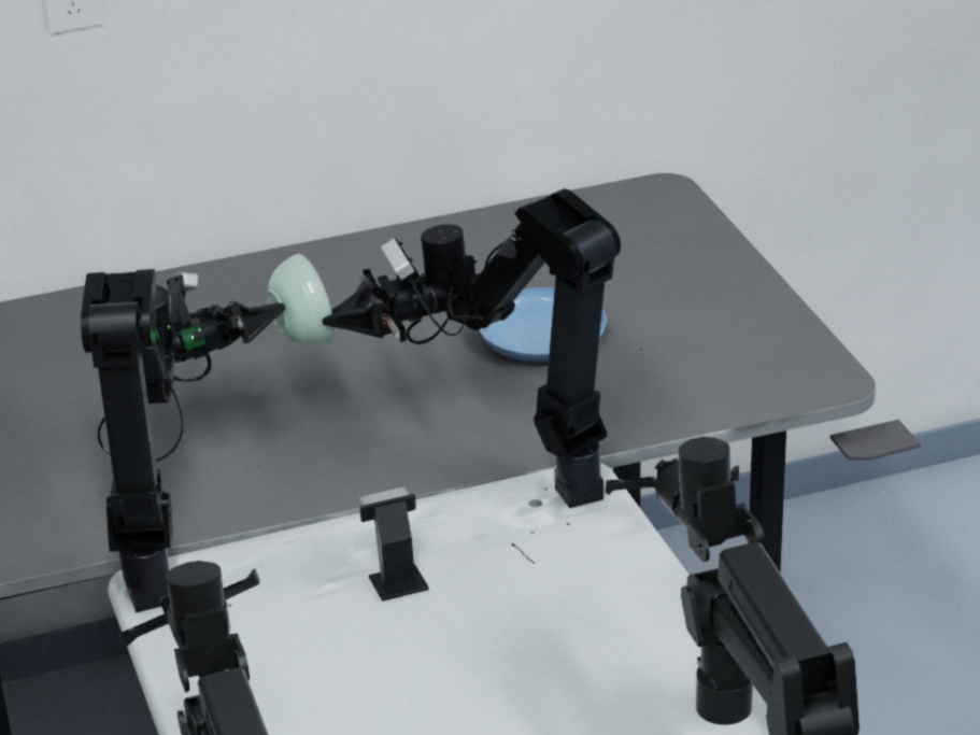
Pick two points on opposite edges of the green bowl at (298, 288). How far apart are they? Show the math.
Real size ≈ 12.6 cm
Opposite edges: (285, 260), (312, 346)
Size in the image = sqrt((312 - 285)^2 + (346 - 260)^2) = 90 px
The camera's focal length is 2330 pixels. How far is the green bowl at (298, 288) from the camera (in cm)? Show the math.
Depth = focal length * real size / size in the image = 2330 * 12.6 / 90 = 326.2 cm
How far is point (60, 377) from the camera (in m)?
3.55
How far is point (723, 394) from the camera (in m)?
3.42
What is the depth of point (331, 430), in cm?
339.2
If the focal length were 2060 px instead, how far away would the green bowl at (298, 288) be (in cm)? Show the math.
Depth = focal length * real size / size in the image = 2060 * 12.6 / 90 = 288.4 cm
